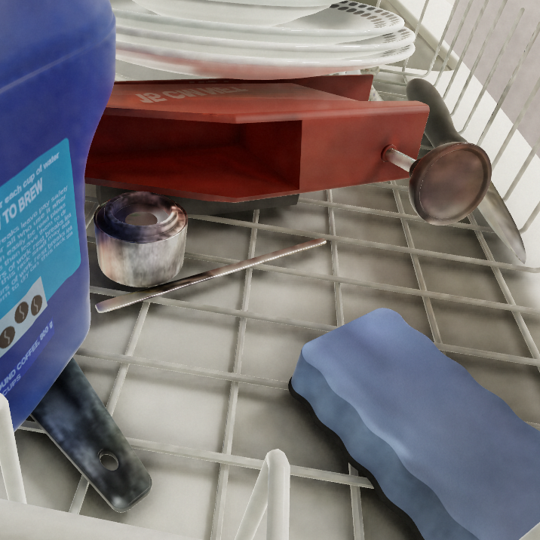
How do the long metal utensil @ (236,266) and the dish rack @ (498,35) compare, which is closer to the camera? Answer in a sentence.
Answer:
Of the long metal utensil @ (236,266) and the dish rack @ (498,35), the one in front from the camera's view is the long metal utensil.
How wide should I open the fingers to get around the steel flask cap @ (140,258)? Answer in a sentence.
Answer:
A grasp on the steel flask cap @ (140,258) requires a jaw opening of about 4.0 centimetres.
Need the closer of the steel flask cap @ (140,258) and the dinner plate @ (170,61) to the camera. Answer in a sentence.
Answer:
In the comparison between the steel flask cap @ (140,258) and the dinner plate @ (170,61), the closer to the camera is the steel flask cap.
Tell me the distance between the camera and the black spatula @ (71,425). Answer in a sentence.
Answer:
Relative to the camera, the black spatula @ (71,425) sits at a depth of 16.9 centimetres.
